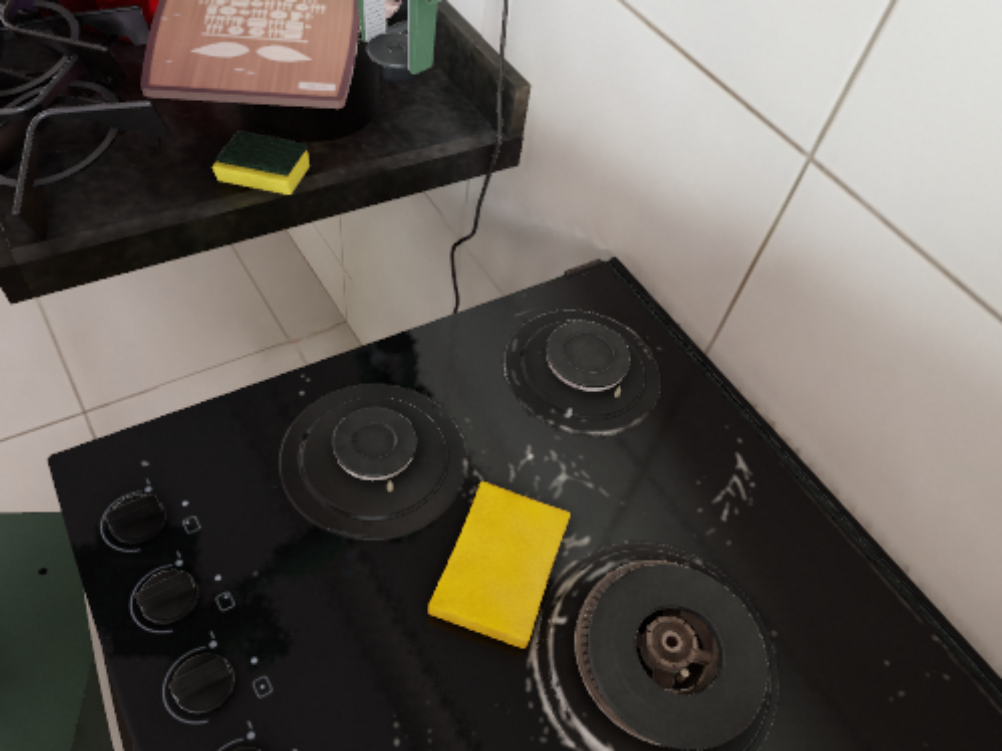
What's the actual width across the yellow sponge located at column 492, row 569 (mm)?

76

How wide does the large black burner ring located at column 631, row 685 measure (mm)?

139

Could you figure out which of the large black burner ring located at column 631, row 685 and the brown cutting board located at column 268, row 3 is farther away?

brown cutting board

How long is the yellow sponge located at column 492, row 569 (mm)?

119

